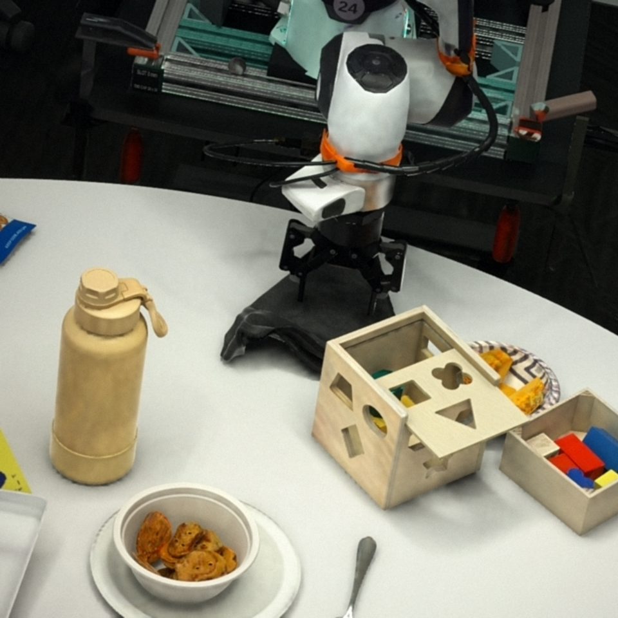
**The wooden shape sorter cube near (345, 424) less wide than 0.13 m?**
No.

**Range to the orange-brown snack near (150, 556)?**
Approximately 2.96 m.

